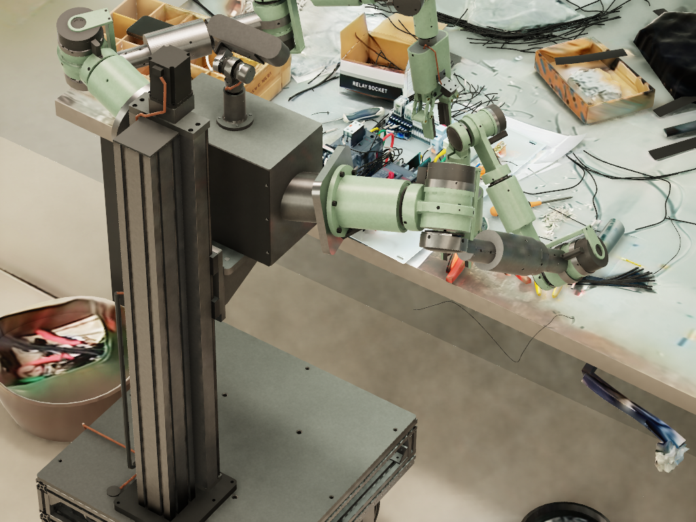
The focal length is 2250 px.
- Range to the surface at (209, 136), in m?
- 4.00 m
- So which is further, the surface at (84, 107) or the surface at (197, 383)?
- the surface at (84, 107)
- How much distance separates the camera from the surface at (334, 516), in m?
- 4.44 m
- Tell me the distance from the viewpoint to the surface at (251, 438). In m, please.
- 4.54 m
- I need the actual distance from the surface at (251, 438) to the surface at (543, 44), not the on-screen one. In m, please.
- 1.21 m
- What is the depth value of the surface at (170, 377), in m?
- 4.13 m
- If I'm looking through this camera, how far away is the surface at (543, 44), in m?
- 5.12 m
